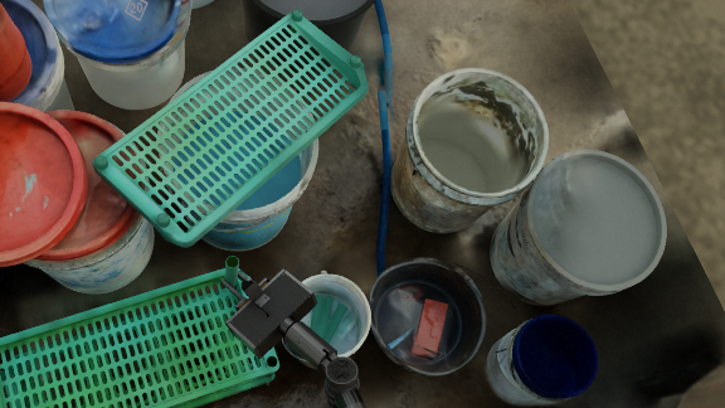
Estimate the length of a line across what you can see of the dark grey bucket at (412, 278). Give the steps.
Physical span ≈ 26.4 cm
Edges: (427, 258), (427, 376)
Apparent span = 376 - 258 = 118 px
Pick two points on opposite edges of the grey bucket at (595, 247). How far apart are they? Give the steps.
Physical span ≈ 39.4 cm
Edges: (533, 304), (635, 168)
Apparent span = √((635 - 533)² + (304 - 168)²) = 170 px
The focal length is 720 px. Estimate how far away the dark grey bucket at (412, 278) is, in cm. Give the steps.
Depth = focal length · physical span / apparent span = 720 · 26.4 / 118 = 161.1 cm
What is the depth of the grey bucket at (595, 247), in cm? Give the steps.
Depth = focal length · physical span / apparent span = 720 · 39.4 / 170 = 166.9 cm
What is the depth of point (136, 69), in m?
1.59
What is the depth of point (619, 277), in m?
1.52
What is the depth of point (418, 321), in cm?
171.0
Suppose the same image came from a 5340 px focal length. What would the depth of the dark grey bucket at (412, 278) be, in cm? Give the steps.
Depth = focal length · physical span / apparent span = 5340 · 26.4 / 118 = 1194.7 cm
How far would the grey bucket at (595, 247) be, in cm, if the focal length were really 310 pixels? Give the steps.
Depth = focal length · physical span / apparent span = 310 · 39.4 / 170 = 71.8 cm
